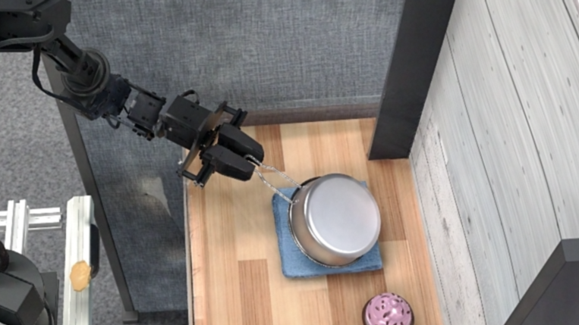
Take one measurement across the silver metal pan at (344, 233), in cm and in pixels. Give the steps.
Physical span ~ 7.9 cm
Opposite edges: (287, 216), (352, 177)
Span in pixels = sqrt((352 - 287)**2 + (216 - 177)**2) = 76 px
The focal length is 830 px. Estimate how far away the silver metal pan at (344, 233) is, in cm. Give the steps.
Distance = focal length * physical span / span in pixels = 830 * 7.9 / 76 = 86.3 cm
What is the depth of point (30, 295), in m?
0.72
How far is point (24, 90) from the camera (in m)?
1.77
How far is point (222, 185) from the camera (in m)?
0.93
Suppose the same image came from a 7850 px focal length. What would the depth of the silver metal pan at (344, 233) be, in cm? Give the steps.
Distance = focal length * physical span / span in pixels = 7850 * 7.9 / 76 = 816.0 cm
